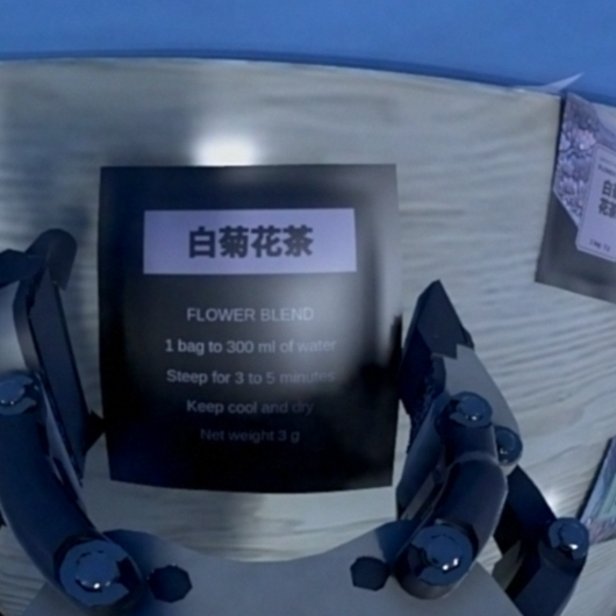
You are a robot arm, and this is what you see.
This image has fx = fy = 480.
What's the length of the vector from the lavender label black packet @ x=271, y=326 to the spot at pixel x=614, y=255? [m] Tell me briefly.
Somewhere around 0.193 m.

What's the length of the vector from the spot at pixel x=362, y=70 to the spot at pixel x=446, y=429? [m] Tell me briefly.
Somewhere around 0.137 m.

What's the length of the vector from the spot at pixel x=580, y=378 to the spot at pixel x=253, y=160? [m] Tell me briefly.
Somewhere around 0.198 m.

